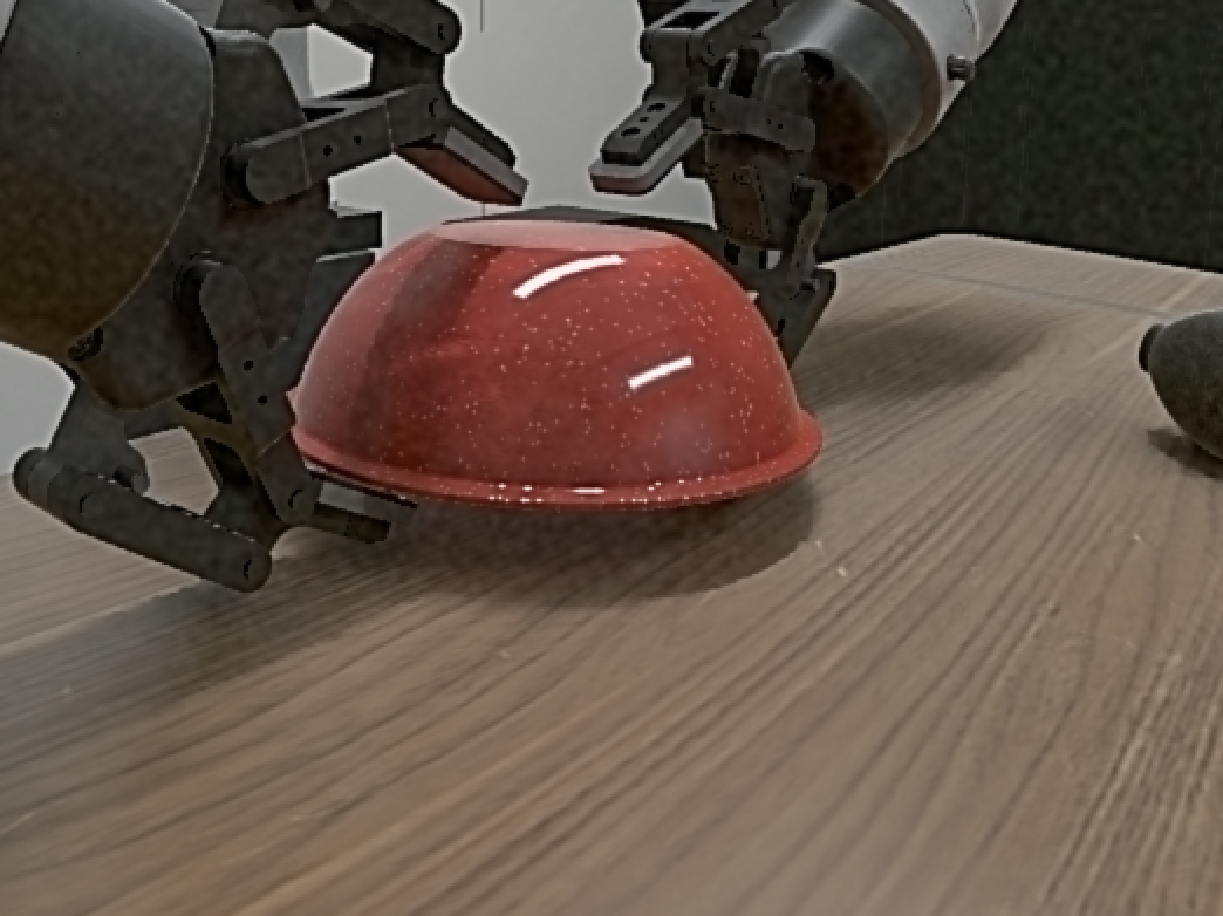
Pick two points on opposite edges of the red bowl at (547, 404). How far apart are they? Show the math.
Real span ≈ 13.2 cm
Edges: (305, 365), (787, 365)
Apparent span = 787 - 305 = 482 px
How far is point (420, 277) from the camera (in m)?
0.301
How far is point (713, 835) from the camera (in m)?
0.183
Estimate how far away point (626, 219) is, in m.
1.823
